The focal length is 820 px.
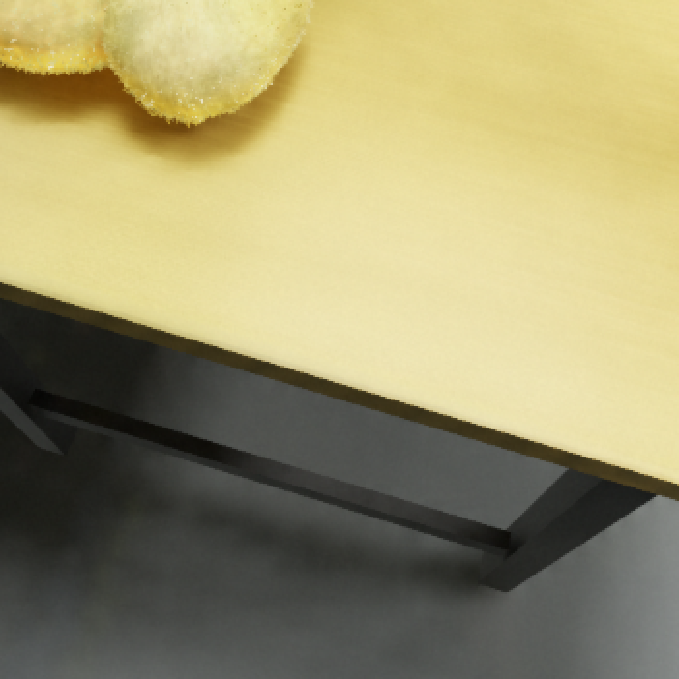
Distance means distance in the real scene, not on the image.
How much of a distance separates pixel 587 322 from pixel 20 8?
343mm

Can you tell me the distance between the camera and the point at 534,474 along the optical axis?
1.173 metres

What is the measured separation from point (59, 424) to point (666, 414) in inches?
34.51

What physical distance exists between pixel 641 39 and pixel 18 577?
0.982 m

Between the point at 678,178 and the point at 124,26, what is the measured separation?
1.077 ft

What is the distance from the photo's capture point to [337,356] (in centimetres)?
42.6

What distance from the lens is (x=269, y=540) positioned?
3.713 ft

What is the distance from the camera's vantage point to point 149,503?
114.7cm

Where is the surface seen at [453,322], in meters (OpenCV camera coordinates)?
(0.061, -0.010, 0.436)

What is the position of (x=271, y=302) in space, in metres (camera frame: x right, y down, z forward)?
(-0.036, -0.021, 0.437)

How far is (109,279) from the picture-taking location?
44.1 cm

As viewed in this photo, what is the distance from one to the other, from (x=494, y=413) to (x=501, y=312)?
56mm

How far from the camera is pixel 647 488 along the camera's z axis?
42.4 centimetres

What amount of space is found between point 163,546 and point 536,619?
49.2 cm

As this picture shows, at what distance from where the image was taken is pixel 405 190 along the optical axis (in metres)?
0.467

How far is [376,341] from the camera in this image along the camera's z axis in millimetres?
430

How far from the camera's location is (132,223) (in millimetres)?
454

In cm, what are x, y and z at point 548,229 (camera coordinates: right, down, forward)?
(11.9, -6.3, 45.9)
